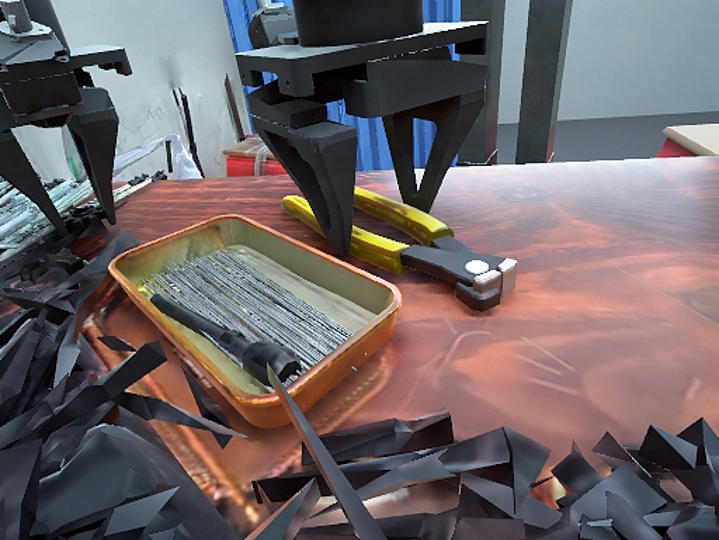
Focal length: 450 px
Where along the depth axis is the orange tray @ x=179, y=266, counting from the camera?
A. 16.2 centimeters
B. 24.6 centimeters
Answer: B
Let me check the distance from point x=18, y=7 to the yellow handled pliers @ x=455, y=266.
A. 19.5 centimeters
B. 38.3 centimeters
C. 5.1 centimeters
D. 10.0 centimeters
Answer: A
Please tell me whether point x=7, y=290 or point x=18, y=7 is farther from the camera.
A. point x=18, y=7
B. point x=7, y=290
Answer: B
Determine whether the yellow handled pliers @ x=455, y=266 or point x=65, y=414 is closer to the camera.
A. the yellow handled pliers @ x=455, y=266
B. point x=65, y=414
Answer: B
What depth would a depth sensor at the camera report for point x=245, y=166?
A. 223.4 centimeters
B. 42.6 centimeters
C. 74.1 centimeters
D. 128.6 centimeters
Answer: D
Which is nearer to the camera, would you say: point x=478, y=466 or point x=537, y=24?
A. point x=537, y=24
B. point x=478, y=466
Answer: B
Camera-to-point x=365, y=17 range?
A. 80.1 centimeters
B. 37.5 centimeters
C. 17.5 centimeters
D. 8.2 centimeters
Answer: C
